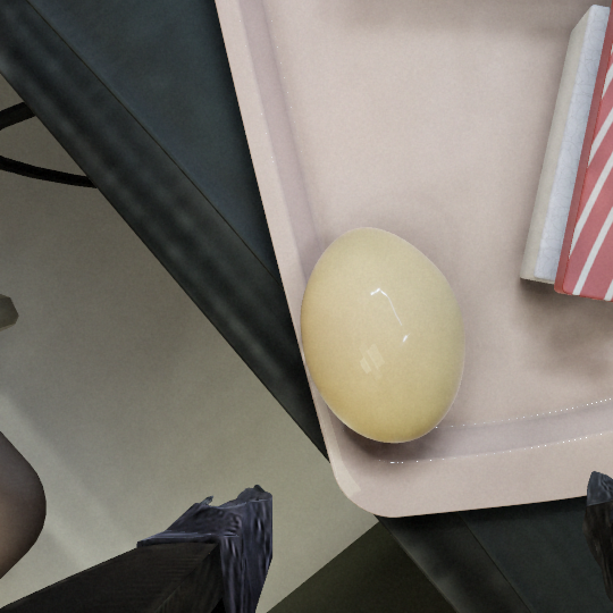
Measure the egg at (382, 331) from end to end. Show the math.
Real size ≈ 5.4 cm
Endpoints: (382, 229), (382, 441)
Apparent size = 441 − 229 = 212 px
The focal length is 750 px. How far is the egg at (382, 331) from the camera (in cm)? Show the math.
Depth = focal length × real size / apparent size = 750 × 5.4 / 212 = 19.1 cm
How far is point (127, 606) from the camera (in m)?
0.090
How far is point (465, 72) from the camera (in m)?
0.214
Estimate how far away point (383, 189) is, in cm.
21.7
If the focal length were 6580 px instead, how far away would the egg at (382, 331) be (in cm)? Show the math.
Depth = focal length × real size / apparent size = 6580 × 5.4 / 212 = 167.6 cm
